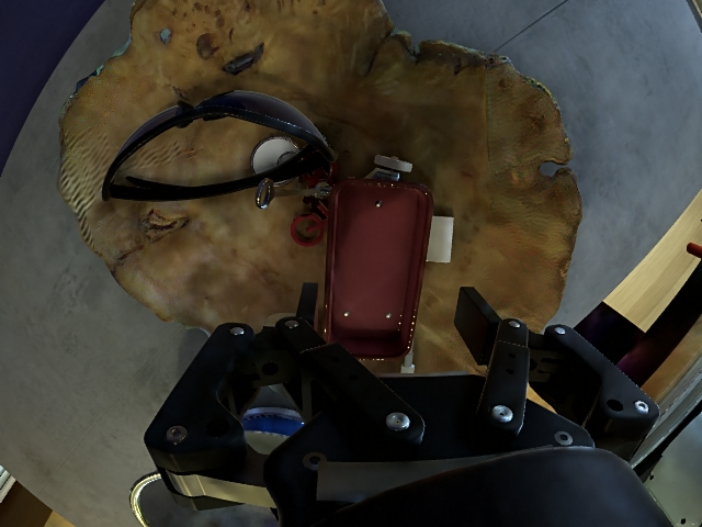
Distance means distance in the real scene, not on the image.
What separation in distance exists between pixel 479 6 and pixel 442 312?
0.675ft

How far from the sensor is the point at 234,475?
65 millimetres

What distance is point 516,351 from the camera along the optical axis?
0.317ft

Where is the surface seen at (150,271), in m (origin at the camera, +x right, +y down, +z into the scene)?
(-0.119, 0.005, 0.185)

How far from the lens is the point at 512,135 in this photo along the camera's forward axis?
16.4 cm

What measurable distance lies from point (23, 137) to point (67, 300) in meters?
0.14

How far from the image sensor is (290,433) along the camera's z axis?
252mm

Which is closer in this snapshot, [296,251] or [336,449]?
[336,449]

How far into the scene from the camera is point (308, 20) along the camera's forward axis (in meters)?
0.15

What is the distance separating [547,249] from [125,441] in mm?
428

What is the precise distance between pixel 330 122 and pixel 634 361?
0.46 metres

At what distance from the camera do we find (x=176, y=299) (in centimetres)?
19.2

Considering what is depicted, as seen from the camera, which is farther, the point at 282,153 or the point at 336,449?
the point at 282,153

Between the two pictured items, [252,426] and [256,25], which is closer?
[256,25]

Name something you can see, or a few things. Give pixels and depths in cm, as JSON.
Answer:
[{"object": "small white round tag", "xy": [269, 153], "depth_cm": 18.9}, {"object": "black sunglasses", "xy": [297, 122], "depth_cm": 16.2}, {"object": "red bicycle key fob", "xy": [321, 224], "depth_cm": 20.6}, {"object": "red toy wagon", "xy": [357, 289], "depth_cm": 19.6}]

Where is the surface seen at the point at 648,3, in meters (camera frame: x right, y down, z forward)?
(0.255, -0.222, 0.161)

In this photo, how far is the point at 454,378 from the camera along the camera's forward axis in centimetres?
9.5

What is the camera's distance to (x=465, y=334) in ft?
0.50
